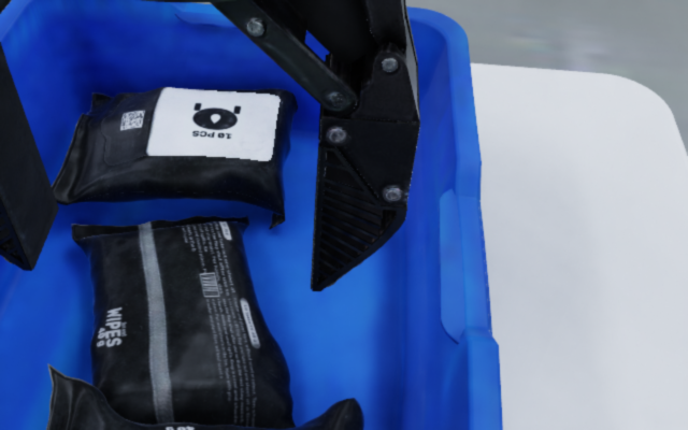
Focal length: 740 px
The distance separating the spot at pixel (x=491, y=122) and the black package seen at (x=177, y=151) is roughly 19.6 centimetres.
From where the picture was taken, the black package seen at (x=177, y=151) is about 36.4 centimetres away.
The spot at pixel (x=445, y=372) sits 27.5 centimetres from the camera.
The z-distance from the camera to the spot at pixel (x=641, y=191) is 41.9 centimetres.
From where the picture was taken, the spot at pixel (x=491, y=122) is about 45.2 centimetres away.
